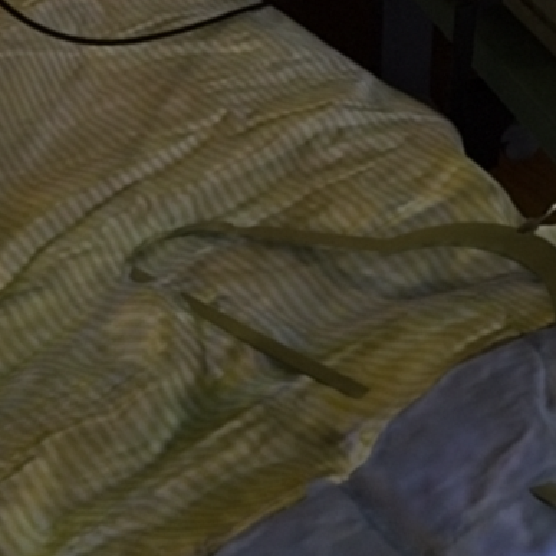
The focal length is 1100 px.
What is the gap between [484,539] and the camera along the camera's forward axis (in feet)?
1.445

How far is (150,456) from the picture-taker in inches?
21.19

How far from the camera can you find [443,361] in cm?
52.3

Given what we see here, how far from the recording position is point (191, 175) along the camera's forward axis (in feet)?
2.344

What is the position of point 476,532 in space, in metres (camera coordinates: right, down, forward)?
(0.080, 0.103, 0.442)

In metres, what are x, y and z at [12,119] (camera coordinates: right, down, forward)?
(-0.187, -0.111, 0.774)

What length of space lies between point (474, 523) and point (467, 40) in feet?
1.472

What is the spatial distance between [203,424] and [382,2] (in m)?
1.275

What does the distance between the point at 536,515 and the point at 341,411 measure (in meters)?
0.113

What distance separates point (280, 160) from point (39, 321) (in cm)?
19.2

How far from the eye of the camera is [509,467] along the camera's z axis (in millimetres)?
459

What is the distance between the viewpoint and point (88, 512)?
0.504 m

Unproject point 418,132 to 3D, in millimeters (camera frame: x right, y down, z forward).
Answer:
(94, -97, 740)

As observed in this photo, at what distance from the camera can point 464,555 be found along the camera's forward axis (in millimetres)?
441

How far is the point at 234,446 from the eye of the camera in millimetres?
520

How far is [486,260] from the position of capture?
62.7 centimetres
